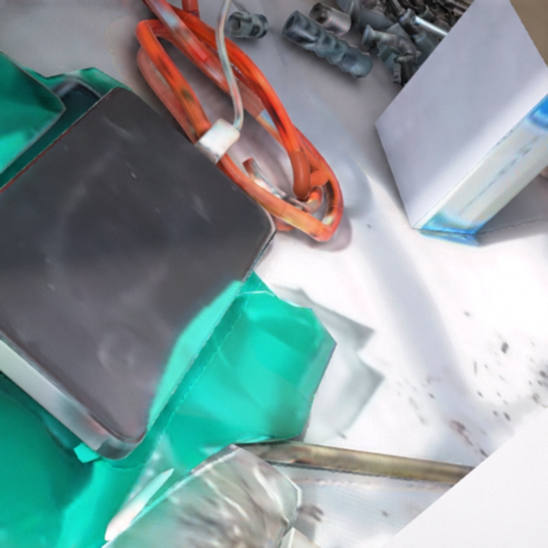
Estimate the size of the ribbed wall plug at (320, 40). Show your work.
Physical size ≈ 4.3 cm
Endpoints: (286, 20), (370, 71)
Apparent size = √((370 − 286)² + (71 − 20)²) = 98 px
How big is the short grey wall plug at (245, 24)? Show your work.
Physical size ≈ 1.7 cm
Endpoints: (227, 23), (267, 26)
Apparent size = √((267 − 227)² + (26 − 23)²) = 40 px
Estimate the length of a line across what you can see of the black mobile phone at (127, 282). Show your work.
Physical size ≈ 7.5 cm
Endpoints: (8, 180), (202, 347)
Apparent size = √((202 − 8)² + (347 − 180)²) = 256 px
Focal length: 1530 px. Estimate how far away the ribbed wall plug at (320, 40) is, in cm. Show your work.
Distance = focal length × physical size / apparent size = 1530 × 4.3 / 98 = 67.1 cm
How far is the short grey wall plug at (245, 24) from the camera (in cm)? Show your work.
Distance = focal length × physical size / apparent size = 1530 × 1.7 / 40 = 65.0 cm
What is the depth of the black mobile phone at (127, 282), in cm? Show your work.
Distance = focal length × physical size / apparent size = 1530 × 7.5 / 256 = 44.8 cm
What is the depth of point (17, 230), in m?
0.435
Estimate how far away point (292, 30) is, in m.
0.652
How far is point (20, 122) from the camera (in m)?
0.477
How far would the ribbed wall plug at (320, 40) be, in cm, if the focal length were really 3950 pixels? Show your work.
Distance = focal length × physical size / apparent size = 3950 × 4.3 / 98 = 173.3 cm
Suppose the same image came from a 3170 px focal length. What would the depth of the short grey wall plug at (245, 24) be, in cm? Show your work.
Distance = focal length × physical size / apparent size = 3170 × 1.7 / 40 = 134.7 cm
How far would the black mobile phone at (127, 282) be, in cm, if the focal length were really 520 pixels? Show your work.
Distance = focal length × physical size / apparent size = 520 × 7.5 / 256 = 15.2 cm
